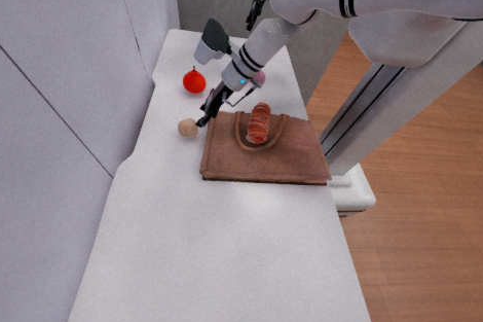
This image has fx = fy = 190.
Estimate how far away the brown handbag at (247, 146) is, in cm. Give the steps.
Real size ≈ 36.2 cm
Endpoints: (204, 145), (322, 150)
Size in pixels = √((322 - 204)² + (150 - 145)²) = 118 px
Distance from the camera = focal length × real size / size in pixels = 190 × 36.2 / 118 = 58.3 cm
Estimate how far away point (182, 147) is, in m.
0.58
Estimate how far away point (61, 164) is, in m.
0.32
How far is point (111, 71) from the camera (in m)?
0.46
